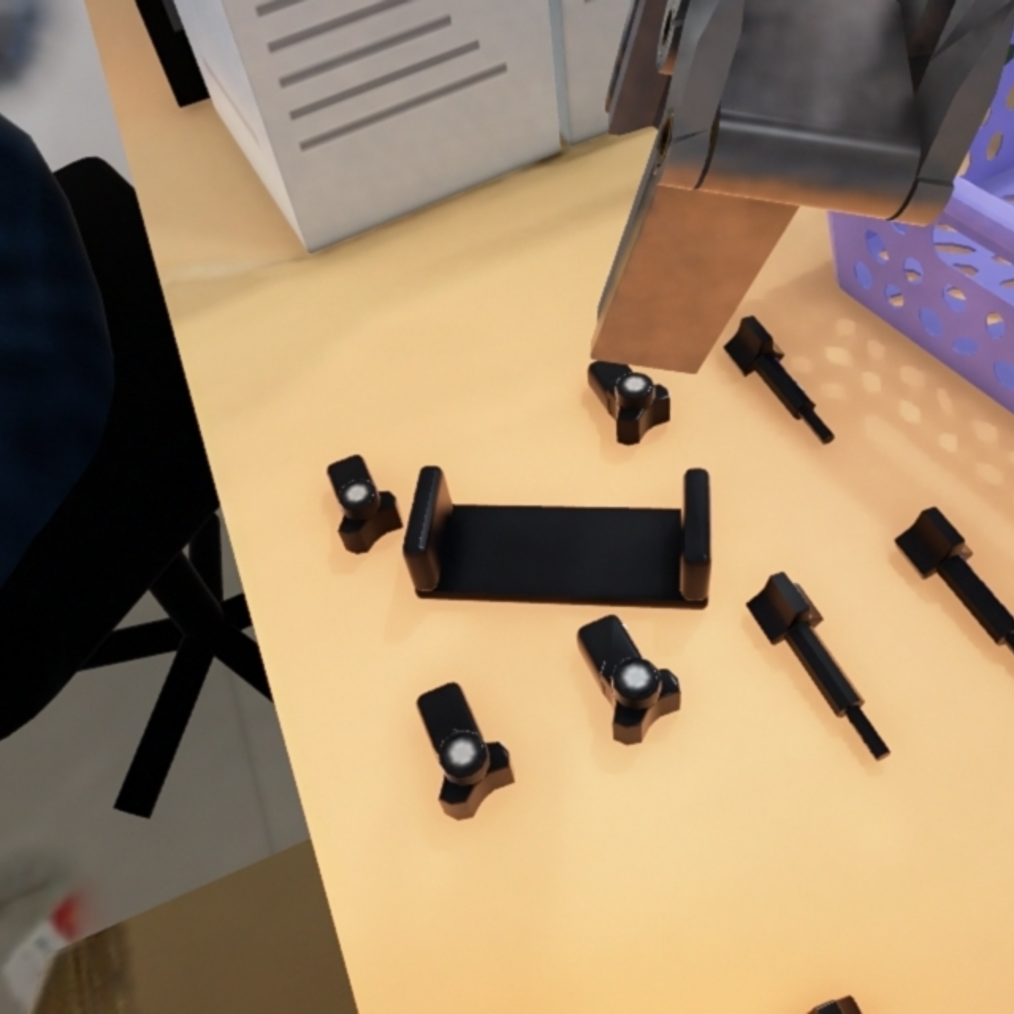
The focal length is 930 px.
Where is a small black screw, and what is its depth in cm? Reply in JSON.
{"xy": [769, 606], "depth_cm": 22.3}
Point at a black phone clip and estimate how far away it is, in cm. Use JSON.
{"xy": [618, 569], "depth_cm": 23.9}
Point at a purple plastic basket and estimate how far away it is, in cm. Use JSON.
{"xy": [984, 362], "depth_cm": 25.4}
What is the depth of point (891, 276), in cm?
26.9
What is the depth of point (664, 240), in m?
0.142
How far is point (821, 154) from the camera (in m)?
0.099
